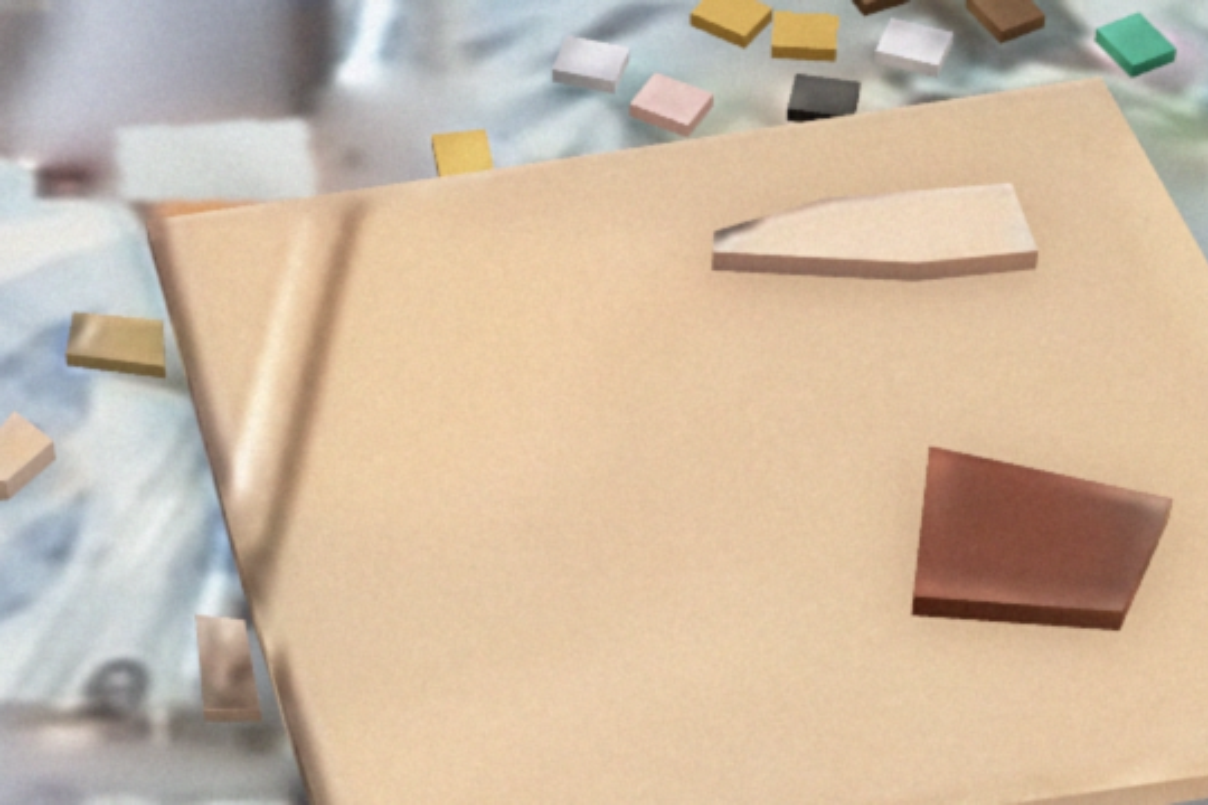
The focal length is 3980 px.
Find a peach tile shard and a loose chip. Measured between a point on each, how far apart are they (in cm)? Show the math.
Peach tile shard: at (862, 249), depth ≈ 61.2 cm
Loose chip: at (909, 52), depth ≈ 65.5 cm
Difference in the image plane ≈ 3.5 cm
Depth difference = 65.5 - 61.2 = 4.3 cm
Total distance = √(difference in the image plane² + depth difference²) = √(3.5² + 4.3²) = 5.5 cm
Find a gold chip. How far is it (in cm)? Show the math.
Position in the image: (88, 336)
Edge pixels: (69, 337), (165, 349)
Apparent size = √((165 - 69)² + (349 - 337)²) = 97 px
Real size ≈ 1.5 cm
Distance = focal length × real size / apparent size = 3980 × 1.5 / 97 = 61.5 cm
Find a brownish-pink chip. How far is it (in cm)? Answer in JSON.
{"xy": [215, 658], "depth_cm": 56.2}
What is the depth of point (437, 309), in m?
0.607
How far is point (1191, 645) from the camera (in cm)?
56.4
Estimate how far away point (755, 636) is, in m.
0.563
